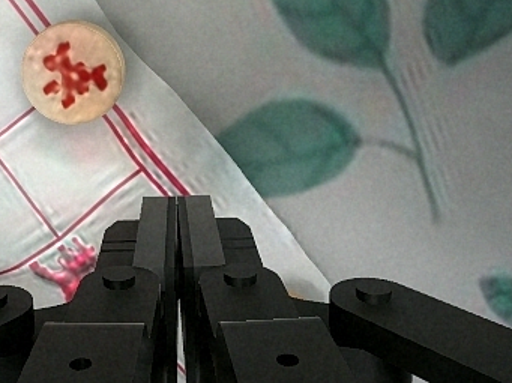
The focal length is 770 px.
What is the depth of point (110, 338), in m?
0.088
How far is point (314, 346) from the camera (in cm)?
8.5
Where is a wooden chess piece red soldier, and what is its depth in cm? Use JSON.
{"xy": [74, 83], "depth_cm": 18.2}
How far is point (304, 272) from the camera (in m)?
0.204
